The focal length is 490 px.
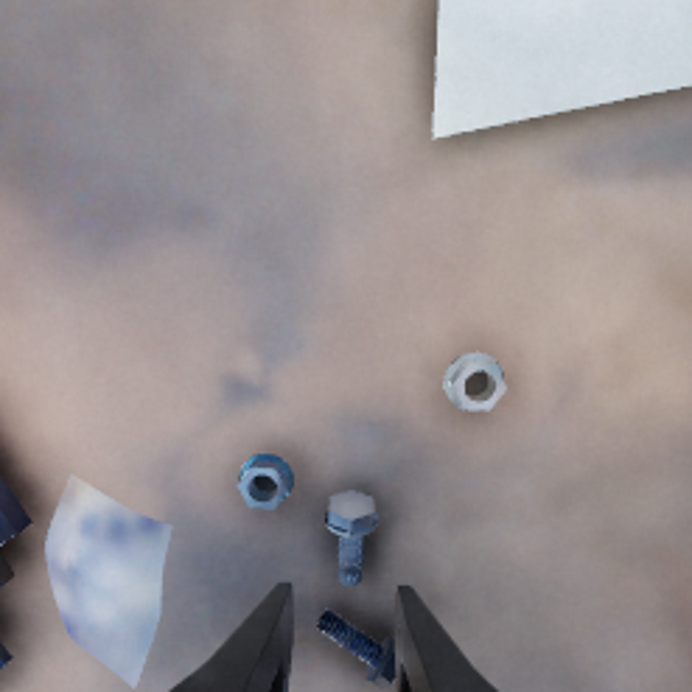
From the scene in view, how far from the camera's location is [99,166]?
0.352 ft

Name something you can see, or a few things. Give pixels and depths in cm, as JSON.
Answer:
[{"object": "bolt", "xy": [351, 525], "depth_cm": 10.1}, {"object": "silver nut", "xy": [472, 360], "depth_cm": 10.7}, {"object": "translucent plastic scrap", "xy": [105, 533], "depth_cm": 10.8}]

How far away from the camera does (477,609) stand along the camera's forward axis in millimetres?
115

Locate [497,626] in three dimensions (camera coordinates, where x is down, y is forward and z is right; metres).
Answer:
(0.073, 0.116, 0.038)

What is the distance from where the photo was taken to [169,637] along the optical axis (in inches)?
4.63

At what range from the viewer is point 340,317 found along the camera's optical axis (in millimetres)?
109

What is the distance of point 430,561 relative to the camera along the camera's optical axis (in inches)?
4.51

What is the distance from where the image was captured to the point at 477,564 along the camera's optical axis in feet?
0.375

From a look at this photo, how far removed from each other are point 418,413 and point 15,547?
0.350 feet

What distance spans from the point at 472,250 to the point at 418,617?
7.3 cm

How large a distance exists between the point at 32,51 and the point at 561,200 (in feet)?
0.359

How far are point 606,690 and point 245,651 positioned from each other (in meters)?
0.108

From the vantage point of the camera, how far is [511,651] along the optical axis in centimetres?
11.6

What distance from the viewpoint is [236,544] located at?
11.5 cm

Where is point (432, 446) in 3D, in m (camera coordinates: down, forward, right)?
(0.026, 0.112, 0.020)
